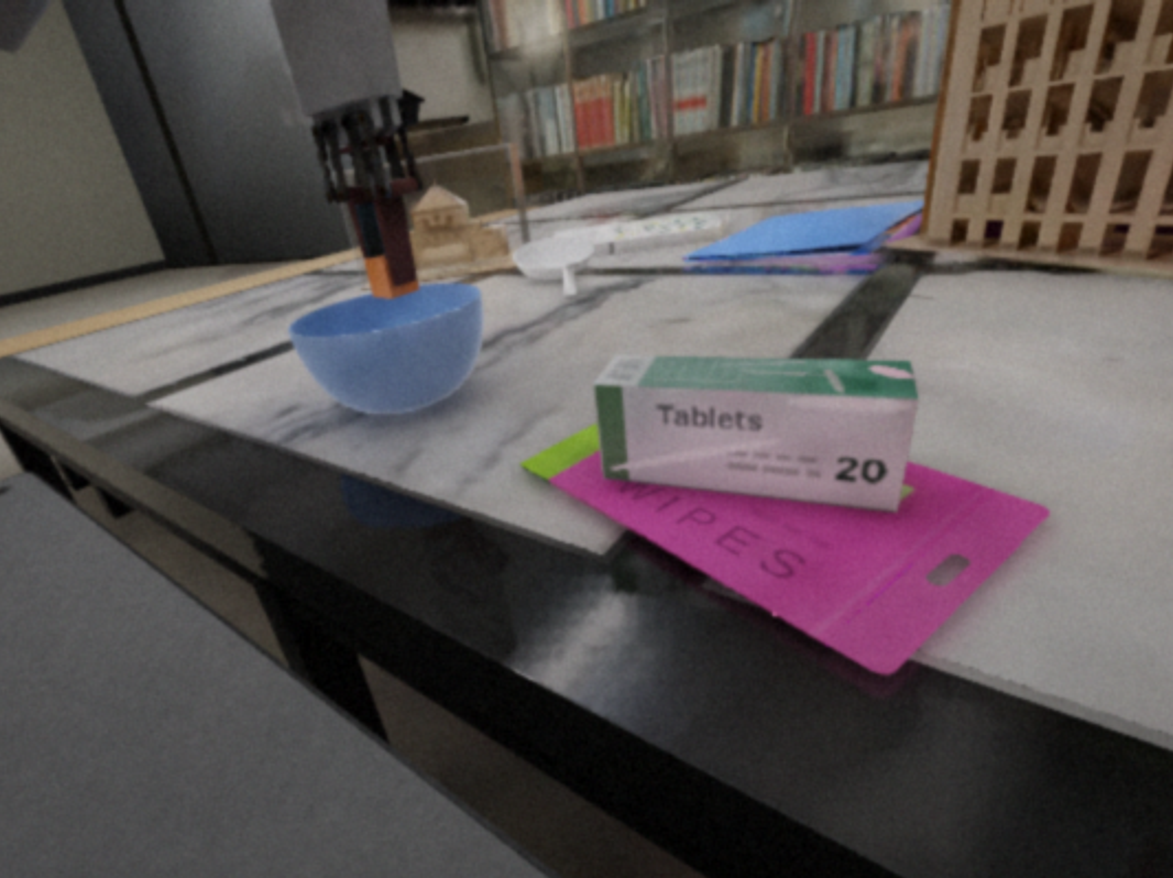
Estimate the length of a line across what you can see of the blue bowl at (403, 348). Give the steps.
Actual span ≈ 13.0 cm
Edge pixels: (303, 366), (481, 337)
Apparent span = √((481 - 303)² + (366 - 337)²) = 180 px
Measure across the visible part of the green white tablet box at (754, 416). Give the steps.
Actual span ≈ 6.3 cm
Edge pixels: (752, 494), (757, 358)
Apparent span = √((757 - 752)² + (494 - 358)²) = 136 px
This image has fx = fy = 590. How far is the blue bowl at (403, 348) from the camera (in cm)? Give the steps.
Depth = focal length × actual span / apparent span = 590 × 13.0 / 180 = 42.6 cm
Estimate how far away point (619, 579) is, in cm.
24.9
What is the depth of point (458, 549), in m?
0.286
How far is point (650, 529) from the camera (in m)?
0.266
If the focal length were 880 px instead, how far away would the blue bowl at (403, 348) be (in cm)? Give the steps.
Depth = focal length × actual span / apparent span = 880 × 13.0 / 180 = 63.6 cm
